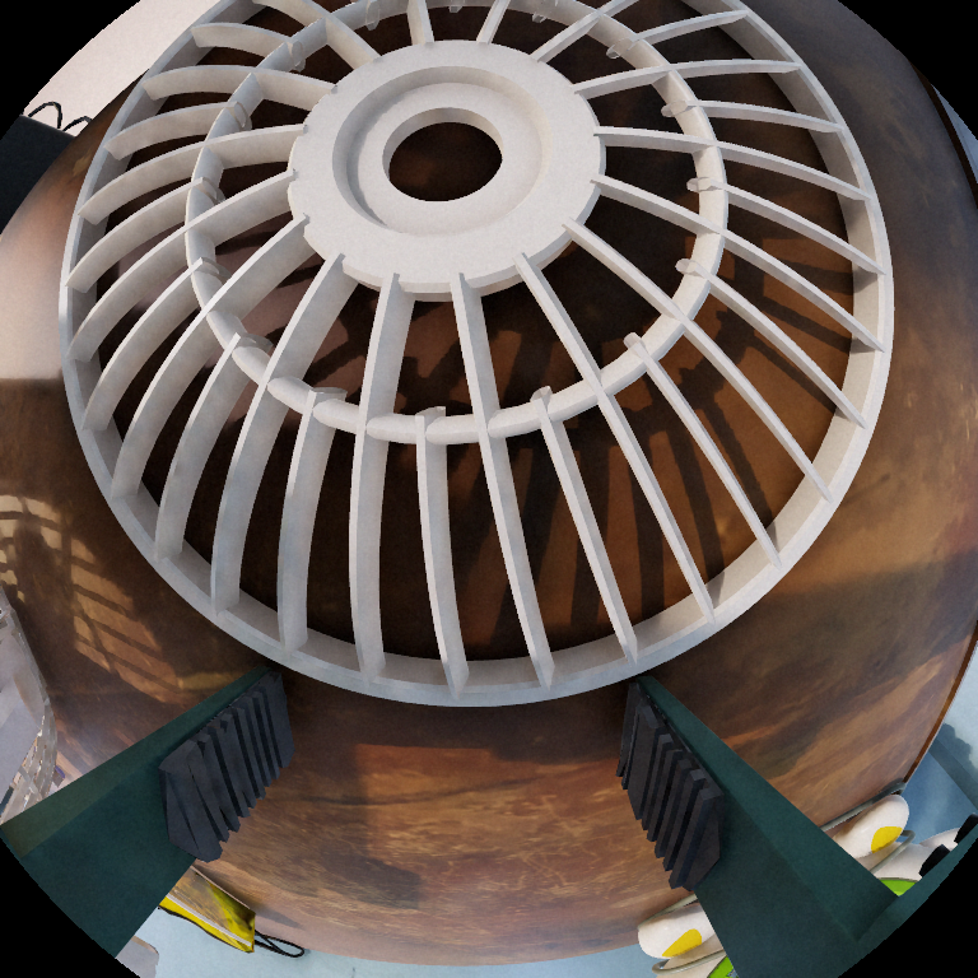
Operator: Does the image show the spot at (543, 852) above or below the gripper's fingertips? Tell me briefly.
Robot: In the image, the spot at (543, 852) is below the gripper's fingertips.
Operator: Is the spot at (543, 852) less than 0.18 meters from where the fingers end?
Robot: yep
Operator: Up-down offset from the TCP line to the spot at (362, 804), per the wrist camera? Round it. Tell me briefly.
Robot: Go 0.04 meters down.
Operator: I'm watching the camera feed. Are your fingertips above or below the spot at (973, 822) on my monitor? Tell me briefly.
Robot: The fingertips appear above the spot at (973, 822) in the 2D image.
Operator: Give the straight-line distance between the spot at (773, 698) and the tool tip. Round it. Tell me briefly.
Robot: About 0.09 meters.
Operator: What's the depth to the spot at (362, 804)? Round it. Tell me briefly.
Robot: 0.10 meters or so.
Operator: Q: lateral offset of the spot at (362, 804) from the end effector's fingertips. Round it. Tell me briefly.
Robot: Looks like 0.03 meters to the left.
